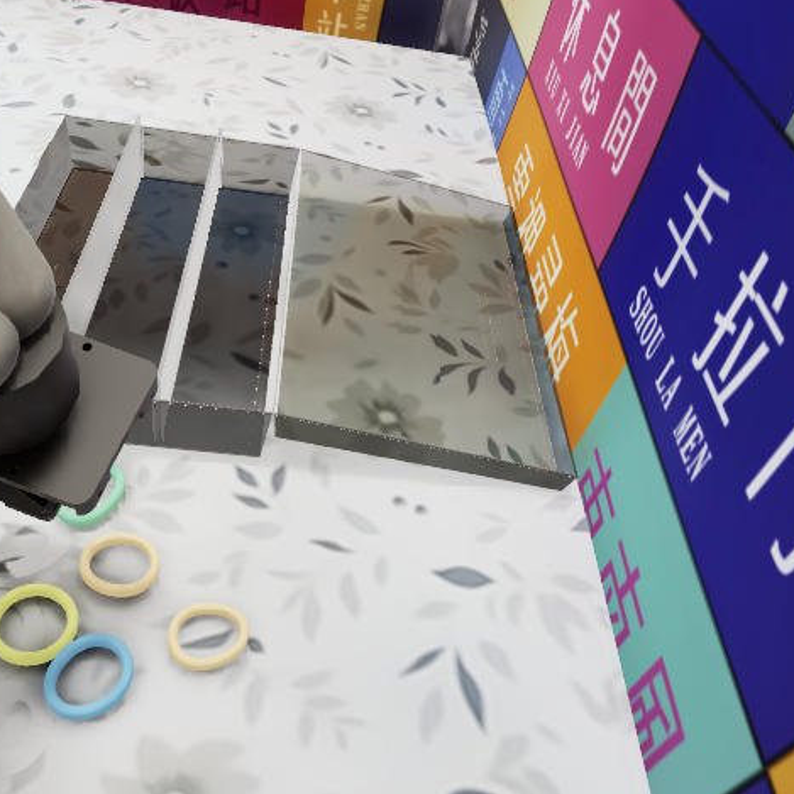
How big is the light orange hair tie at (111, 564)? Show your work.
Actual size ≈ 4.1 cm
Edges: (79, 564), (160, 564)
Size in pixels = 160 − 79 = 81 px
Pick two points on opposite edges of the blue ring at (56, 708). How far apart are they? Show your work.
Actual size ≈ 3.8 cm
Edges: (61, 650), (115, 704)
Size in pixels = √((115 − 61)² + (704 − 650)²) = 76 px
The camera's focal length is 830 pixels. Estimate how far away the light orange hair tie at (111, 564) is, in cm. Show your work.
Depth = focal length × actual size ÷ size in pixels = 830 × 4.1 ÷ 81 = 42.0 cm
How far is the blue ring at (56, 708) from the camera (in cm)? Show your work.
Depth = focal length × actual size ÷ size in pixels = 830 × 3.8 ÷ 76 = 41.5 cm
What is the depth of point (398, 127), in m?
0.86
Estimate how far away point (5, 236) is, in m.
0.27
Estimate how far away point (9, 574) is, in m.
0.43
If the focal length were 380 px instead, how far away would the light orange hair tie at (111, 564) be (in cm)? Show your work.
Depth = focal length × actual size ÷ size in pixels = 380 × 4.1 ÷ 81 = 19.2 cm
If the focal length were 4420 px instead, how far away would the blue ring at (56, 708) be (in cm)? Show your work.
Depth = focal length × actual size ÷ size in pixels = 4420 × 3.8 ÷ 76 = 221.0 cm
